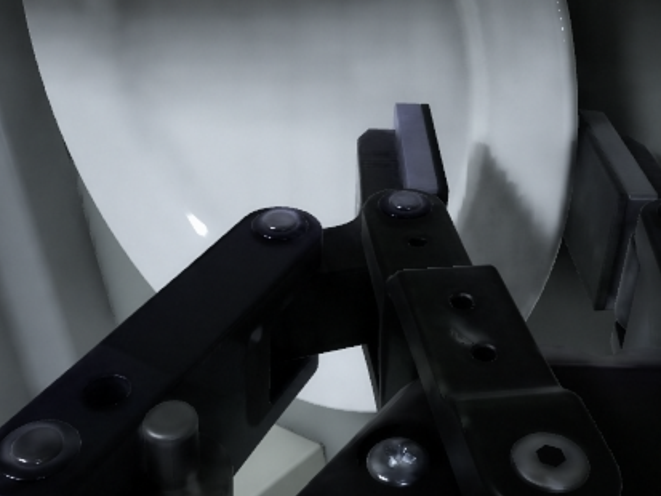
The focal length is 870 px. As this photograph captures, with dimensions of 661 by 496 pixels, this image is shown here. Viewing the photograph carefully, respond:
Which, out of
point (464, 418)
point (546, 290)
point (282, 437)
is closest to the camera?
point (464, 418)

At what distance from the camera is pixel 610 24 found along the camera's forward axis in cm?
16.0

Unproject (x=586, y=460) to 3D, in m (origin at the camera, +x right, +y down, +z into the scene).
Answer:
(0.022, 0.018, 0.073)

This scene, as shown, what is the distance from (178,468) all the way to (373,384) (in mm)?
44

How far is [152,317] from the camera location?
102 mm

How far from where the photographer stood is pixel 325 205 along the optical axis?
22.9 cm

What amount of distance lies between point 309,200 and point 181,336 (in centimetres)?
13.6

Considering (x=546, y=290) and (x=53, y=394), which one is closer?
(x=53, y=394)

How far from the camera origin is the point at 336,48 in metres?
0.204

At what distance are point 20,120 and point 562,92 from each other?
226mm

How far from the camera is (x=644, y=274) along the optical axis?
12.1cm

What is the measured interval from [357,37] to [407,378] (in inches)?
4.24

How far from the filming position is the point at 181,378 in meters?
0.093

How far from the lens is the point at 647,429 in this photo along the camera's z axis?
3.54 inches

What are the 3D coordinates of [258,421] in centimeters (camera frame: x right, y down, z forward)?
(-1.0, 2.3, 11.6)

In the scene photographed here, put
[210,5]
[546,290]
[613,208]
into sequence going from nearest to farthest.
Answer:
[613,208] → [546,290] → [210,5]

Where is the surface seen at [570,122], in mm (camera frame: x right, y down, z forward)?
(42, -22, 150)

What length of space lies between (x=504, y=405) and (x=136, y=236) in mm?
213

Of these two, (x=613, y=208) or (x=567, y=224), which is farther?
(x=567, y=224)

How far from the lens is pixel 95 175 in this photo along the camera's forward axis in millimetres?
280

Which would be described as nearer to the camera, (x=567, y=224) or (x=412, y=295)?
(x=412, y=295)

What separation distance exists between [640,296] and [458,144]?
0.241 ft

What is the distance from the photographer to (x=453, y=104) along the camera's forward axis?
18.5cm
